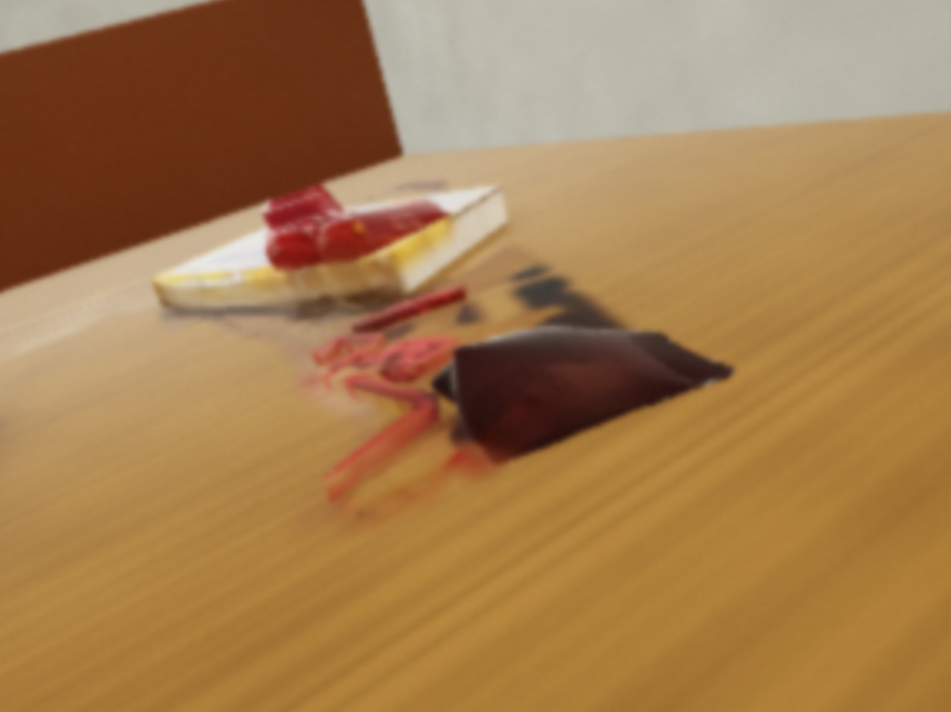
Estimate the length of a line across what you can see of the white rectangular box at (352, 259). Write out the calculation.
Physical span ~ 43.6 cm
Opposite edges: (160, 299), (491, 231)
Apparent span = sqrt((491 - 160)**2 + (299 - 231)**2) = 338 px
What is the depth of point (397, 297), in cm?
58.5
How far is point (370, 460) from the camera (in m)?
0.33
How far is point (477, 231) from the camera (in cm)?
69.2
